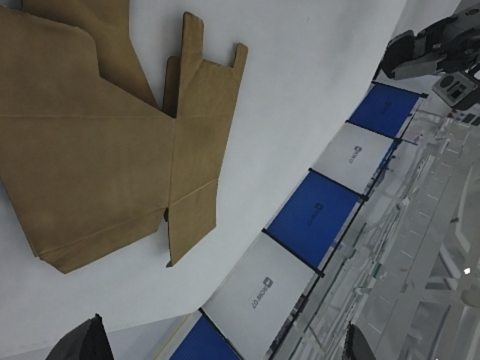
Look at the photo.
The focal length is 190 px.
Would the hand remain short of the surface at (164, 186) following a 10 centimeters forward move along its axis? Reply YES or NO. NO.
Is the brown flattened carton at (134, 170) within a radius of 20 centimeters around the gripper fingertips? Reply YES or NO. YES.
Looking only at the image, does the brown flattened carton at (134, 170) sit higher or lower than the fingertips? In the image, the brown flattened carton at (134, 170) appears higher than the fingertips.
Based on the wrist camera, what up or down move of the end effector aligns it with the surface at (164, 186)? Move 5.0 centimeters up.
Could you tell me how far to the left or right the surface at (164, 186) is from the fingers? For the surface at (164, 186): 6.6 centimeters left.
